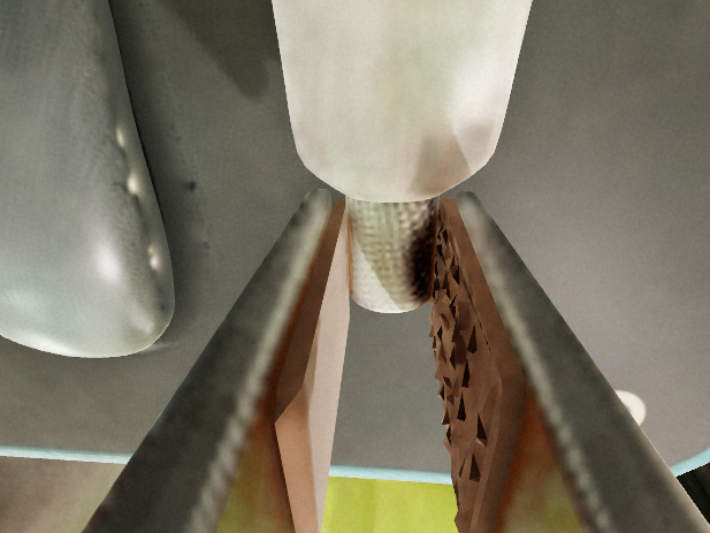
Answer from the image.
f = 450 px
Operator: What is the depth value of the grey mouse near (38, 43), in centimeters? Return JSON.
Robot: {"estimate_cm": 10.1}
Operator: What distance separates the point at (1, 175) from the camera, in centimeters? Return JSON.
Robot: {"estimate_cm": 10.7}
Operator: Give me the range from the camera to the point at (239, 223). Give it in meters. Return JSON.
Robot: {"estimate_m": 0.141}
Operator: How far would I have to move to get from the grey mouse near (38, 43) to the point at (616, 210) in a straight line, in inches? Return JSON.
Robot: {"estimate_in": 5.9}
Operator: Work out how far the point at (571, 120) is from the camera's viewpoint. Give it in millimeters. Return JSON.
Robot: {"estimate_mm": 118}
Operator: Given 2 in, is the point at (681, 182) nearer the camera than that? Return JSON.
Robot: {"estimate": false}
